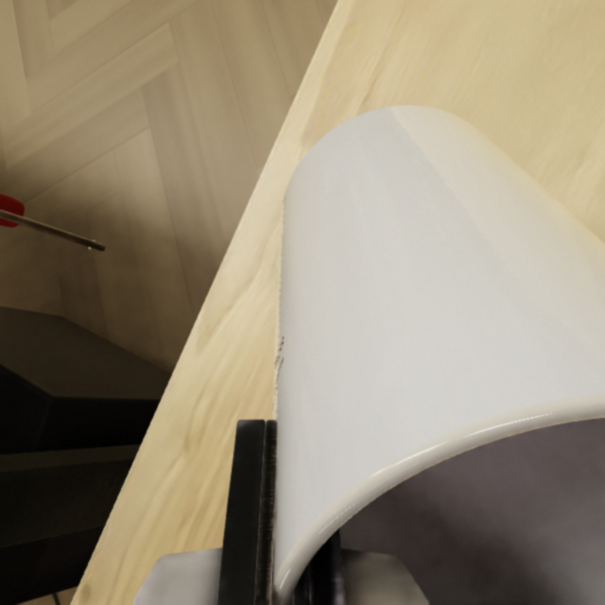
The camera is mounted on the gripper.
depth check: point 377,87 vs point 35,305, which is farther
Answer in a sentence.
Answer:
The farther one is point 35,305.
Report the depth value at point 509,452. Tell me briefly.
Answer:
6.5 inches or so.
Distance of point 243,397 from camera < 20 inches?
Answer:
Yes
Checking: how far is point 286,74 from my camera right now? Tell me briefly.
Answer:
Around 44.2 inches.
